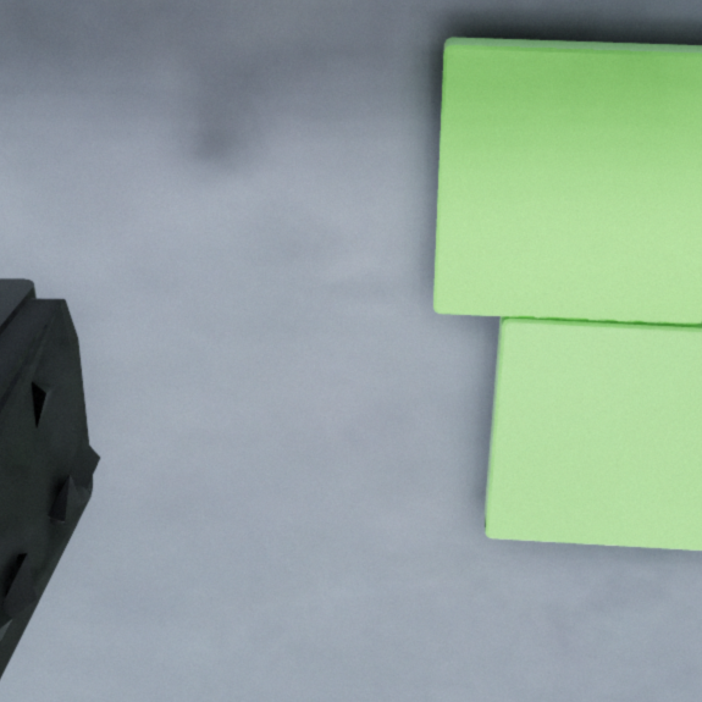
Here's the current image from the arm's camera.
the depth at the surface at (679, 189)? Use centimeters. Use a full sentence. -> From the lens, the surface at (679, 189) is about 9.7 centimeters away.
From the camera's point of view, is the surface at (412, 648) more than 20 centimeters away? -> No.
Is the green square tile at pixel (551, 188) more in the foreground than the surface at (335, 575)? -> Yes.
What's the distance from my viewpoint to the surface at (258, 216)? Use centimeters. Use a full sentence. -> The distance from the camera to the surface at (258, 216) comes out to 10.7 centimeters.
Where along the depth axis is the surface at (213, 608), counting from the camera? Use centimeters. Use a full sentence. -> The camera is separated from the surface at (213, 608) by 13.0 centimeters.
